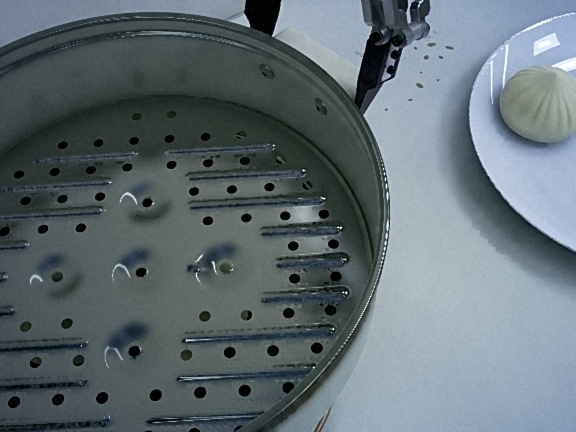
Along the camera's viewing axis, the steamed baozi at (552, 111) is 67 cm out.
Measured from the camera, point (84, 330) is 44 cm away.
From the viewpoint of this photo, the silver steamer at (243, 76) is 50 cm away.
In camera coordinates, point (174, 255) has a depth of 46 cm.
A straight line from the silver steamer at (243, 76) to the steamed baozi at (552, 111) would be 31 cm long.
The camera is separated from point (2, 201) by 49 cm.
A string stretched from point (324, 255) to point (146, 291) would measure 11 cm.
